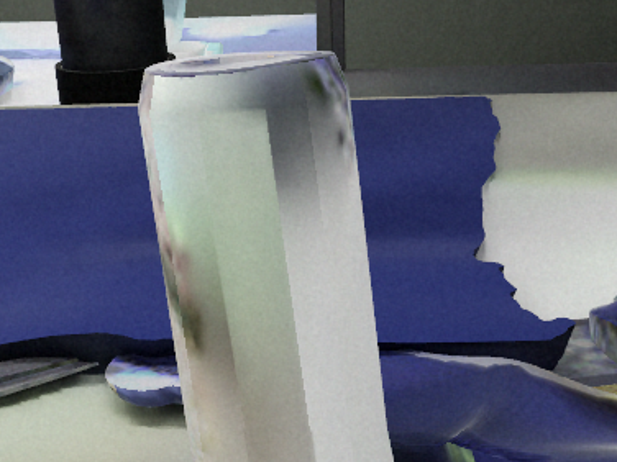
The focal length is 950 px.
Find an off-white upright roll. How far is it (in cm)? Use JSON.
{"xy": [296, 415], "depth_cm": 28.2}
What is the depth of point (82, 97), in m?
1.198
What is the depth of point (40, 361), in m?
0.481
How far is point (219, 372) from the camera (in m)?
0.284
